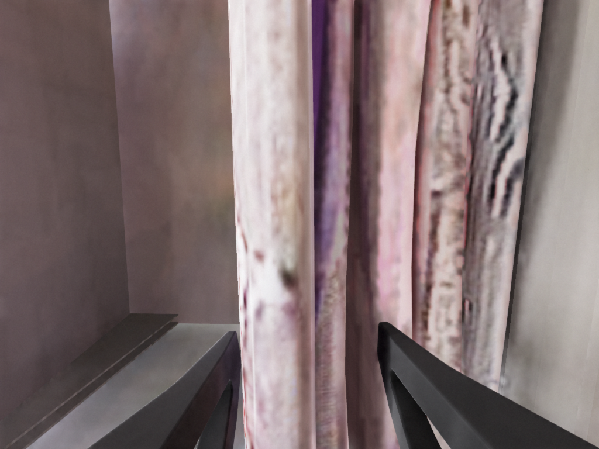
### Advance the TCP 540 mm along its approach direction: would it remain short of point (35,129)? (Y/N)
N

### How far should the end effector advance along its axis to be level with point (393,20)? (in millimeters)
57 mm

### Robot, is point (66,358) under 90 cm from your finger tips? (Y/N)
Y

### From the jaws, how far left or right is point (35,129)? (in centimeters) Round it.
26 cm to the left

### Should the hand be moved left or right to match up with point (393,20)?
right

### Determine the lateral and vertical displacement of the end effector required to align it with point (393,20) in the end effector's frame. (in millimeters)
34 mm to the right, 101 mm up

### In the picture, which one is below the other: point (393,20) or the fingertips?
the fingertips

